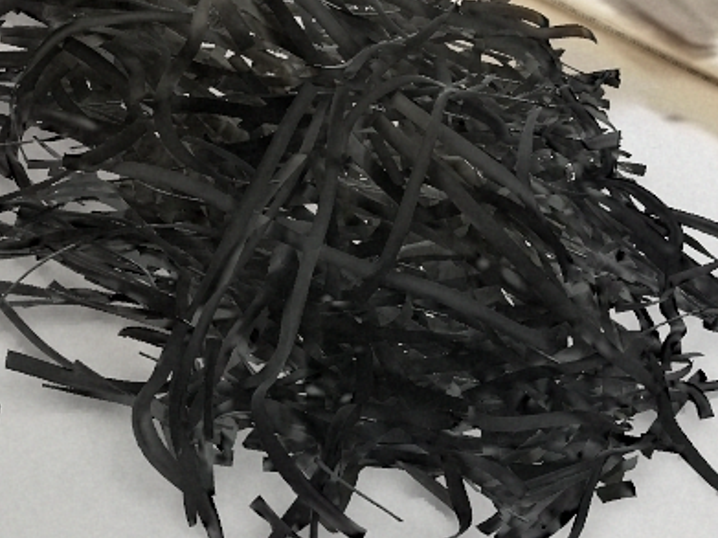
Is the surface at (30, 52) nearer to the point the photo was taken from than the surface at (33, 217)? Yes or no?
No.
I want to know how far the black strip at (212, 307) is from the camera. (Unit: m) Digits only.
0.654
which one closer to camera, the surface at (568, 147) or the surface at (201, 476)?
surface at (201, 476)
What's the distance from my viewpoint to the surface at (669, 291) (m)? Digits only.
0.764
